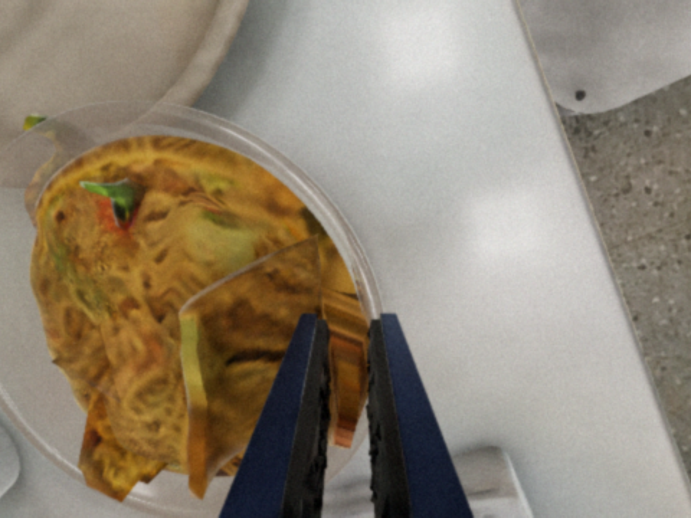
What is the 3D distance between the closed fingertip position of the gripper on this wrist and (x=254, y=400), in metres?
0.02

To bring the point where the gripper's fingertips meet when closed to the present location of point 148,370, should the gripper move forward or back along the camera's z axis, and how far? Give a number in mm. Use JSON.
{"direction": "forward", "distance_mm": 25}

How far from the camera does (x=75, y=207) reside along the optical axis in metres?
0.12

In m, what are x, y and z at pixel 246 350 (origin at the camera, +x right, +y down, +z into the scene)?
(-0.022, 0.021, 0.098)

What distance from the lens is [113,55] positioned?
0.16 metres

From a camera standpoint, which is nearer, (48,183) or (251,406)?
(251,406)

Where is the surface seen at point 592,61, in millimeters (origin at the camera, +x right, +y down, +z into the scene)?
(296, -238, 516)

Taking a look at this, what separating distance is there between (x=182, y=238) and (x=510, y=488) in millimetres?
149

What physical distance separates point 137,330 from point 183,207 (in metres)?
0.04

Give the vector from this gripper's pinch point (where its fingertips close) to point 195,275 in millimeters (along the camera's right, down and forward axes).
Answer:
(-40, -21, 14)

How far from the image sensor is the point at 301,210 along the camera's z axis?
0.11 meters

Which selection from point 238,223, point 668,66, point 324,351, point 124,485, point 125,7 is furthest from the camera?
point 668,66

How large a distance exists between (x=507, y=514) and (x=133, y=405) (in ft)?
0.46

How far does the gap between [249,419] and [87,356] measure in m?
0.06

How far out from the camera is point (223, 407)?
95 mm

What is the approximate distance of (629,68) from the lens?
1.680 ft

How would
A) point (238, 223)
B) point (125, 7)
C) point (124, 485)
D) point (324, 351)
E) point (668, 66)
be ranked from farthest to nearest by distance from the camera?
1. point (668, 66)
2. point (125, 7)
3. point (124, 485)
4. point (238, 223)
5. point (324, 351)

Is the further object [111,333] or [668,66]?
[668,66]

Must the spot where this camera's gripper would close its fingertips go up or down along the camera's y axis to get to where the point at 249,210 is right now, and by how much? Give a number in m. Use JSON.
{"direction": "up", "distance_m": 0.038}

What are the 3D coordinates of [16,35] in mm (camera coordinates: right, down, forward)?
(-124, -85, 165)

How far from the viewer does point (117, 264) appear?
0.12m

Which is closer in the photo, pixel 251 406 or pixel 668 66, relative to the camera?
pixel 251 406

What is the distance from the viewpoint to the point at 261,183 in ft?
0.36

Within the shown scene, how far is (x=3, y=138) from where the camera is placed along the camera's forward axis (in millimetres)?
167

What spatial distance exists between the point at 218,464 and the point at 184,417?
0.04 meters

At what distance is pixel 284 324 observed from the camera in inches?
4.02

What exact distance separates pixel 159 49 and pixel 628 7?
1.844 feet
